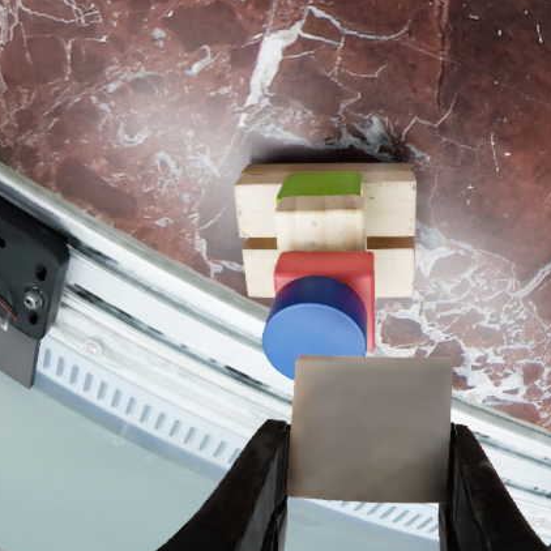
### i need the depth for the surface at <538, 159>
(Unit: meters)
0.199 meters.

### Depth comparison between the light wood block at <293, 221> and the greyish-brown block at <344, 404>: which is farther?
The light wood block.

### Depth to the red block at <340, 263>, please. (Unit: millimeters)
150 millimeters.

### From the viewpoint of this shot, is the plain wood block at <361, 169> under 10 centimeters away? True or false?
False.

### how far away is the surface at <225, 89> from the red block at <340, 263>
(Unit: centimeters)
10.9 centimeters.

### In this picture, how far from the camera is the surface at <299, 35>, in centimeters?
19.3 centimeters.

